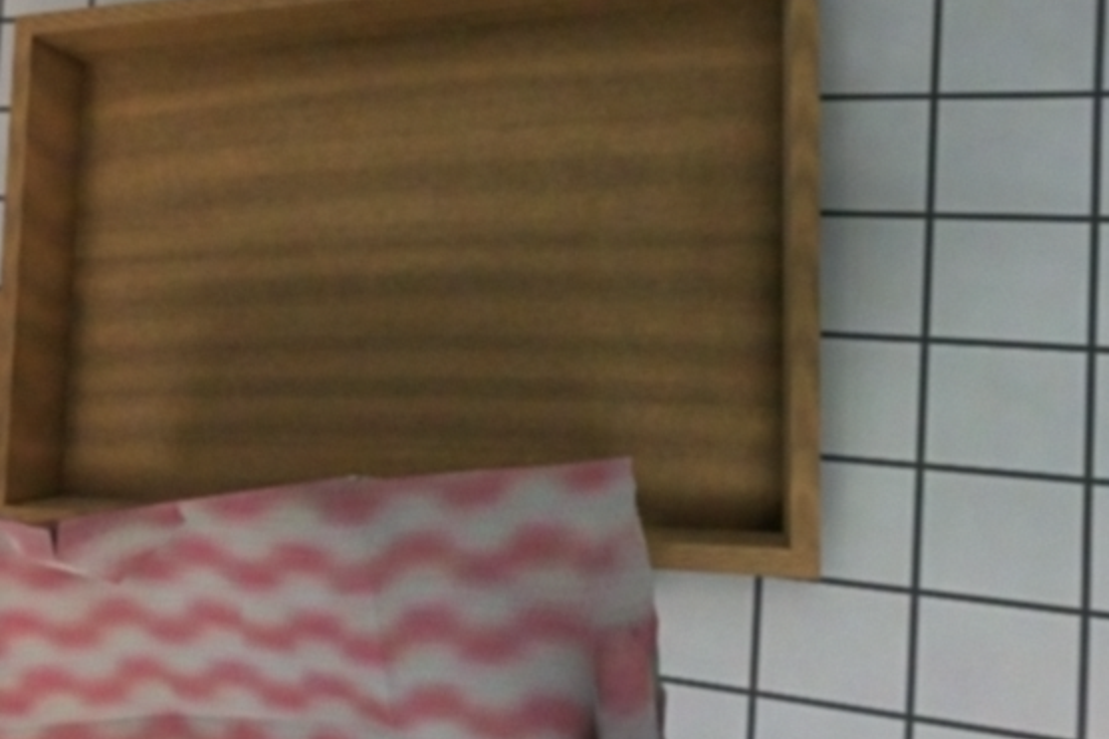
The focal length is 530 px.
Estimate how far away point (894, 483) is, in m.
0.169
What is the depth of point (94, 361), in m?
0.208
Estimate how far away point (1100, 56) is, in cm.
16.6
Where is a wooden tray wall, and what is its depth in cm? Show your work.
Location: (38, 349)
Opposite edges: (24, 501), (49, 44)
Apparent size = sqrt((49 - 24)^2 + (501 - 44)^2) = 458 px
True size ≈ 17.3 cm
Distance = focal length * true size / apparent size = 530 * 17.3 / 458 = 20.0 cm
